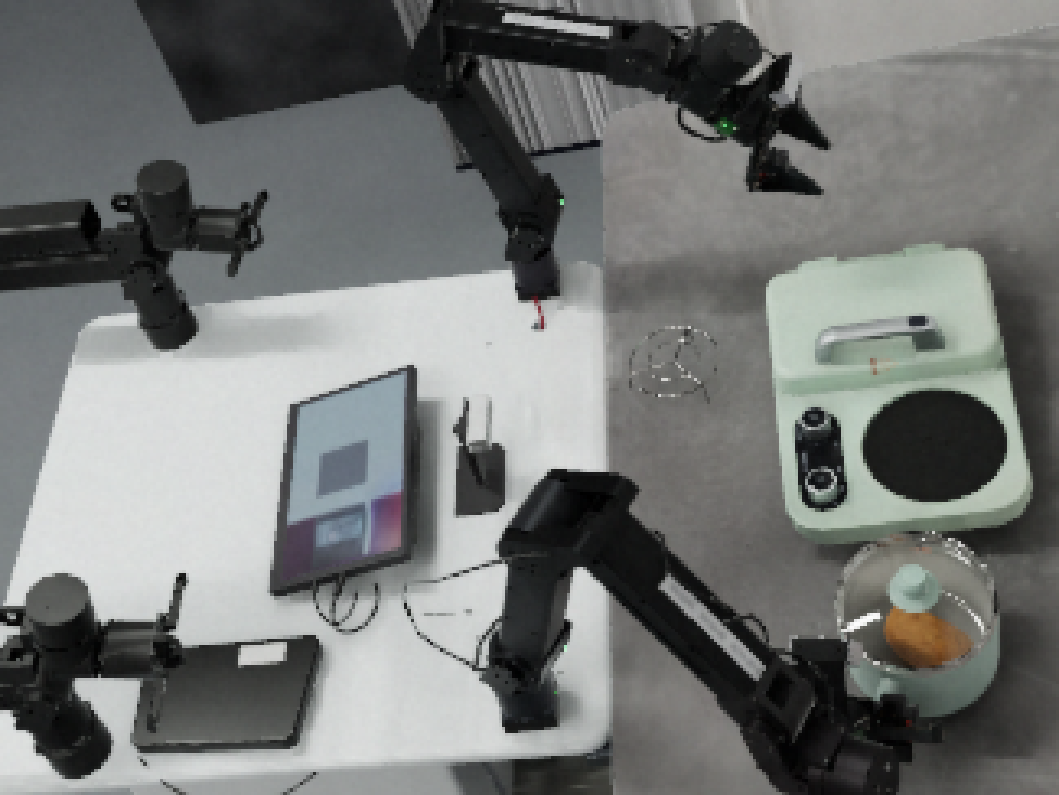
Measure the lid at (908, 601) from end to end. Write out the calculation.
Actual span ≈ 15.6 cm
Edges: (834, 601), (996, 601)
Apparent span = 996 - 834 = 162 px
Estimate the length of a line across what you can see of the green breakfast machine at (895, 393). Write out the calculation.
Actual span ≈ 25.9 cm
Edges: (775, 408), (1009, 379)
Apparent span = sqrt((1009 - 775)^2 + (408 - 379)^2) = 236 px
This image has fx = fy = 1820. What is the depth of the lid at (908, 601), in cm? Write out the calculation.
Distance = focal length * actual span / apparent span = 1820 * 15.6 / 162 = 175.3 cm
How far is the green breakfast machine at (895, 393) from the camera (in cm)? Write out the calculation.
Distance = focal length * actual span / apparent span = 1820 * 25.9 / 236 = 199.7 cm
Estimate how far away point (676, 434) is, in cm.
213.2
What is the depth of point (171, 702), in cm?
196.8
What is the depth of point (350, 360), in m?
2.318
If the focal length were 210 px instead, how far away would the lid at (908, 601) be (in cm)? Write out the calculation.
Distance = focal length * actual span / apparent span = 210 * 15.6 / 162 = 20.2 cm
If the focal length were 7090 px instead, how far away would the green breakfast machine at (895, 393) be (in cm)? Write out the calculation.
Distance = focal length * actual span / apparent span = 7090 * 25.9 / 236 = 778.1 cm
